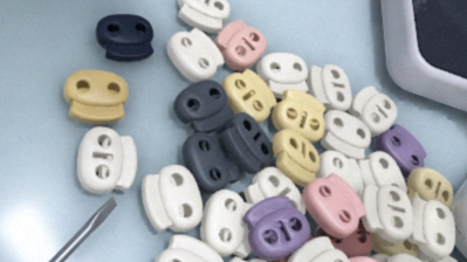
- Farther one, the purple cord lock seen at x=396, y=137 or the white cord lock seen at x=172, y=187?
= purple cord lock
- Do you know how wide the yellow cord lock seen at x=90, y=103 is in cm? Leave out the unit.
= 1.9
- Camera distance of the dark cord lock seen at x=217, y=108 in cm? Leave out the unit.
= 18.1
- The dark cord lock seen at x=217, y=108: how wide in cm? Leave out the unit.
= 1.8
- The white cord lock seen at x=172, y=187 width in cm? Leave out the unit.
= 1.7
